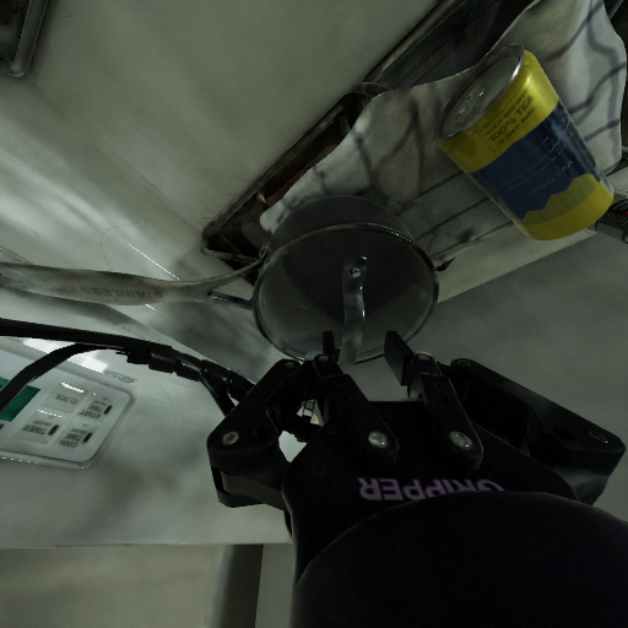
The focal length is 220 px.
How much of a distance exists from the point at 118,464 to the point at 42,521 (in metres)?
0.042

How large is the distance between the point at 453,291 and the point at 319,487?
35.5 cm

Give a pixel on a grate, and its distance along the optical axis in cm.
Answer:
(345, 101), 19.6 cm

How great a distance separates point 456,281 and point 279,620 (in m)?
0.497

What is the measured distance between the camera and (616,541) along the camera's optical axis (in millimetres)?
32

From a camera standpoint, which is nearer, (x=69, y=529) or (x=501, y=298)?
(x=69, y=529)

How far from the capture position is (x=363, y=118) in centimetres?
18.0

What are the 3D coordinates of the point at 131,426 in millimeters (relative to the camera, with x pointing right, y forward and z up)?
(-153, 189, -94)

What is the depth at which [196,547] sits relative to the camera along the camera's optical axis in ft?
1.199

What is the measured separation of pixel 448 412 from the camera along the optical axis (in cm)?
7.9

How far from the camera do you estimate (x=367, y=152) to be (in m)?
0.193

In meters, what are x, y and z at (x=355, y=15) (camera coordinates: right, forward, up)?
(0.031, 0.168, 0.223)

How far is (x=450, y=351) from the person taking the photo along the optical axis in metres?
0.337

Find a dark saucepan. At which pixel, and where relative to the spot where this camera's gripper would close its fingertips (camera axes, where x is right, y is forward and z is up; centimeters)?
[337, 209], offset (-1.4, 0.5, 10.3)

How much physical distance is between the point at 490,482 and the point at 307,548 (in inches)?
2.05

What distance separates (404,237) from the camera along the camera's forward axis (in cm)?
15.5

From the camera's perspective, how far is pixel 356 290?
17.0 centimetres

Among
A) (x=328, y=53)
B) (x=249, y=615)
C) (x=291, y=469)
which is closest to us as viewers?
(x=291, y=469)

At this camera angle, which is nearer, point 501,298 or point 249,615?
point 501,298
